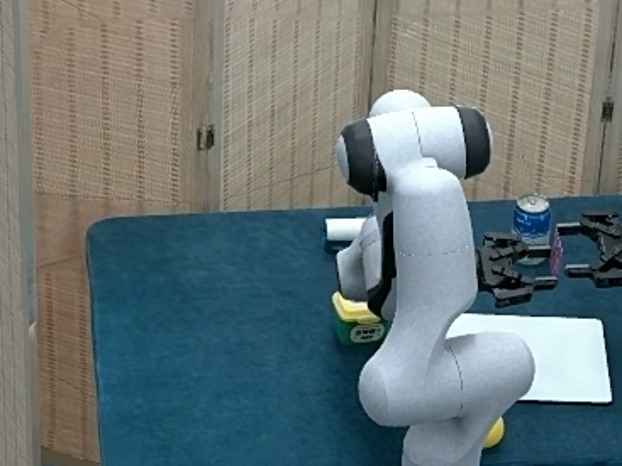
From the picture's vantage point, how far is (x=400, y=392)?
146.80 inches

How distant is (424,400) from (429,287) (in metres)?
0.159

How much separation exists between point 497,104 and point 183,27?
66.5 centimetres

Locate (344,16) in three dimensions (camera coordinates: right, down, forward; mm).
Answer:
(61, -392, 4902)

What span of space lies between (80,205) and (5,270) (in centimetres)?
23.8

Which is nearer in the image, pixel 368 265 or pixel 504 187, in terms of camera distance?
pixel 368 265

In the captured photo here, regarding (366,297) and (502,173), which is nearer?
(366,297)

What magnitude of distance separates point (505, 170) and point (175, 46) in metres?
0.734

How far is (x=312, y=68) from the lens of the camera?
4875 millimetres

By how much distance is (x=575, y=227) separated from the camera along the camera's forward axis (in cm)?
427.4

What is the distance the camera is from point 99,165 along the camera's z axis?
188.60 inches

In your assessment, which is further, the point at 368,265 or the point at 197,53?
the point at 197,53

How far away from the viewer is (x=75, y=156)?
15.744 feet

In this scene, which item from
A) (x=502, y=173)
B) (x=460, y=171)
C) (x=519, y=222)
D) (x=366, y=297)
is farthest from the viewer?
(x=502, y=173)

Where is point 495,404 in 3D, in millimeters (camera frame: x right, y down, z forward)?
(259, 240, 3788)

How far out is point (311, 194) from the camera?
5.040 metres

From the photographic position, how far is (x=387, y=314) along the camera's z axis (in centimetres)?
410.3

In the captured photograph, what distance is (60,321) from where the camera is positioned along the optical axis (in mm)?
5021

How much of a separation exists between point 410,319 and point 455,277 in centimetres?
8.6

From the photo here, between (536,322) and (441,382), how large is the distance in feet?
2.442

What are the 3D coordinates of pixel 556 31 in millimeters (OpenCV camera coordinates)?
(433, -355, 4769)

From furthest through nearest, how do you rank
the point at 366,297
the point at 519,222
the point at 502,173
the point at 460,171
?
the point at 502,173, the point at 519,222, the point at 366,297, the point at 460,171

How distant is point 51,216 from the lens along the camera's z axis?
489.2 cm
